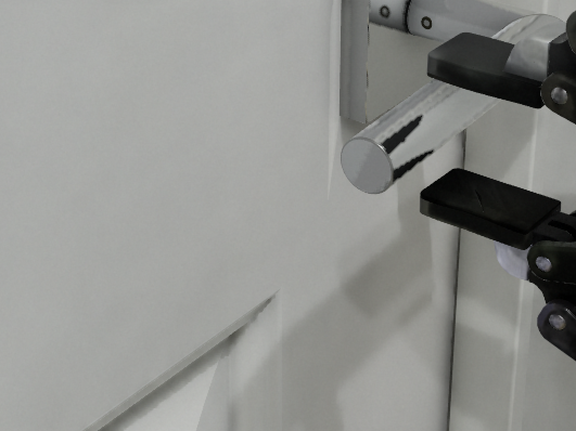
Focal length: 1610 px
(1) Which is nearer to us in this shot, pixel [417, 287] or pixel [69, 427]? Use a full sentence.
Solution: Looking at pixel [417, 287] and pixel [69, 427], the camera sits closer to pixel [69, 427].
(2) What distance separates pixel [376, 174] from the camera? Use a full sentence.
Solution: Pixel [376, 174] appears at a camera distance of 0.46 m.
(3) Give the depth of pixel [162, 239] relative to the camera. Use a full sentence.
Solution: The image puts pixel [162, 239] at a depth of 0.49 m.
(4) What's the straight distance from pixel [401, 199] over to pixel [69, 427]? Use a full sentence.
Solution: The direct distance between pixel [401, 199] and pixel [69, 427] works out to 0.18 m.
